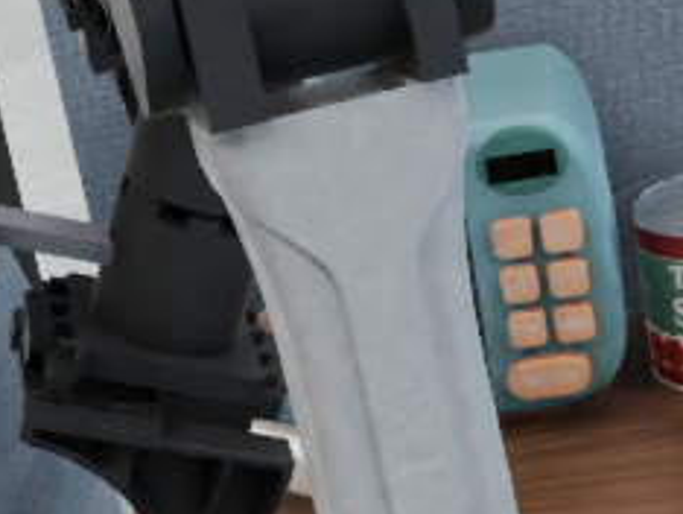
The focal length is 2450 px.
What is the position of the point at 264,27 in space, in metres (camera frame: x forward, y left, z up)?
(0.596, 0.019, 0.056)

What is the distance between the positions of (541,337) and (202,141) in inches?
19.26

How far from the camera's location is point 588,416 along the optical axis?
3.663ft

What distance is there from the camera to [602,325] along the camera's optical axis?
1087mm

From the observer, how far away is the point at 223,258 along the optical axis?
89.0cm

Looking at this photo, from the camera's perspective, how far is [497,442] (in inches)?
24.66

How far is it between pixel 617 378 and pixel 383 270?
21.66 inches

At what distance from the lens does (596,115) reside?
46.37 inches

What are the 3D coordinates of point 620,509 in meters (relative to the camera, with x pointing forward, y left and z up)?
(1.040, -0.119, -0.107)

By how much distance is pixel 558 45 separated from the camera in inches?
45.82

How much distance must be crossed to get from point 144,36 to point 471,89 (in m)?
0.523

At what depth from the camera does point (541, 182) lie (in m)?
1.058

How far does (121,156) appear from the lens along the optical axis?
3.966 ft

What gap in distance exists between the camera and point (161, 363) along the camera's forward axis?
89.0 centimetres

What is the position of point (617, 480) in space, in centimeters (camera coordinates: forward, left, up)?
(106.1, -12.0, -9.7)
